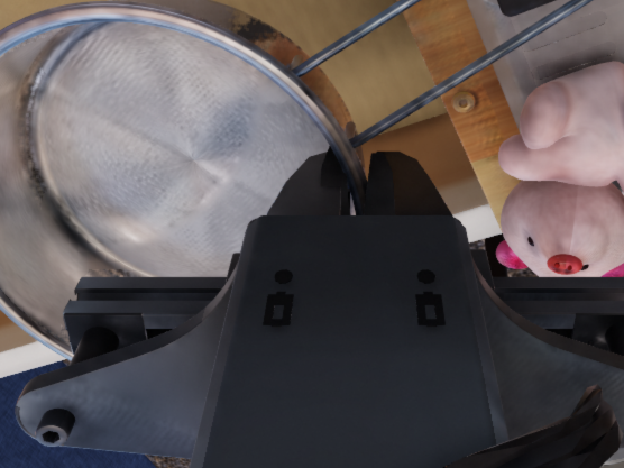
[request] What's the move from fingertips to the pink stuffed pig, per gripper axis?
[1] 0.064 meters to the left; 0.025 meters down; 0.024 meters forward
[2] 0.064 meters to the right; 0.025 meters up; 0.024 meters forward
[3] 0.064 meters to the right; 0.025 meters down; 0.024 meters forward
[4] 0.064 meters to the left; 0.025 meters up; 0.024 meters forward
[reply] 3
